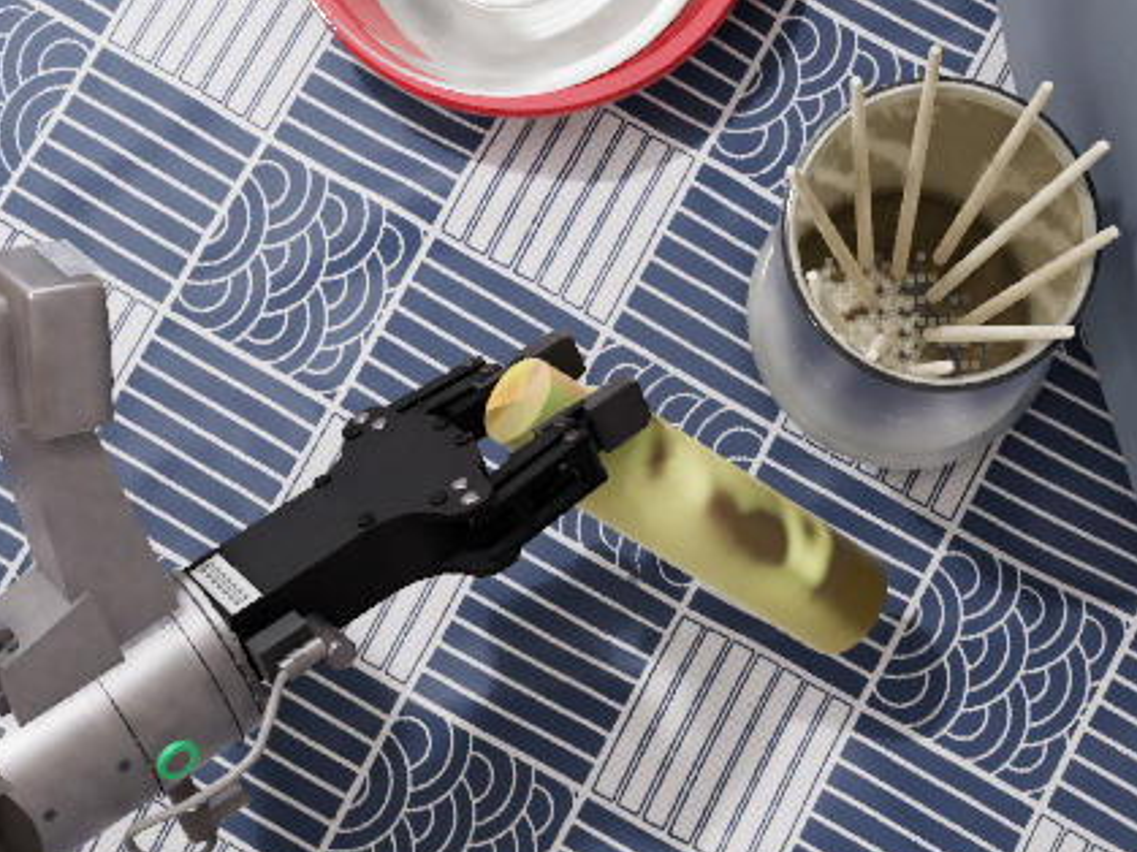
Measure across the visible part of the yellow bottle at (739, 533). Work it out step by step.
Real span ≈ 4.0 cm
Edges: (708, 585), (768, 485)
Span in the image = √((768 - 708)² + (585 - 485)²) = 117 px
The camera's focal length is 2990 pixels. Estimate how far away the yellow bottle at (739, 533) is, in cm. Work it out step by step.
Depth = focal length · real span / span in the image = 2990 · 4.0 / 117 = 102.2 cm
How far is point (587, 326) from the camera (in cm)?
114.6
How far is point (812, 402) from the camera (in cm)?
109.9
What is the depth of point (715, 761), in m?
1.107
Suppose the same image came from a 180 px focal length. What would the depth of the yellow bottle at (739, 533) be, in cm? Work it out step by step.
Depth = focal length · real span / span in the image = 180 · 4.0 / 117 = 6.2 cm
